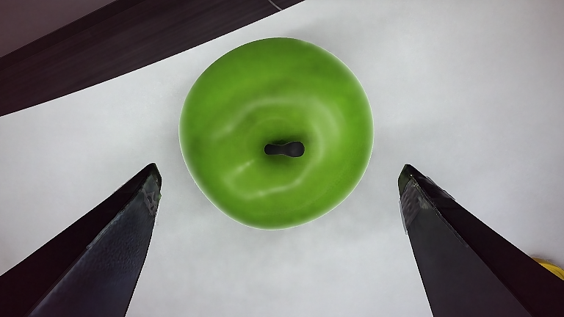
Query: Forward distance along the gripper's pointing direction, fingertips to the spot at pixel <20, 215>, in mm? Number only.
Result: 29
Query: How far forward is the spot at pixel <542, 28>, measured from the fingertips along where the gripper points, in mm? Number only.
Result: 85
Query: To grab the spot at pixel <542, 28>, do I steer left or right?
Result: right
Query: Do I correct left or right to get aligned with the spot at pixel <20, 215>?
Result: left
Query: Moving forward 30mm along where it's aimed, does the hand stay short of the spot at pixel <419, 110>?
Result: yes
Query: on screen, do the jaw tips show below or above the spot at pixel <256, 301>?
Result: above
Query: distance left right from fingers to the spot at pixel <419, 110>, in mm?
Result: 81 right
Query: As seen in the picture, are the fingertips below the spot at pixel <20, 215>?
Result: no
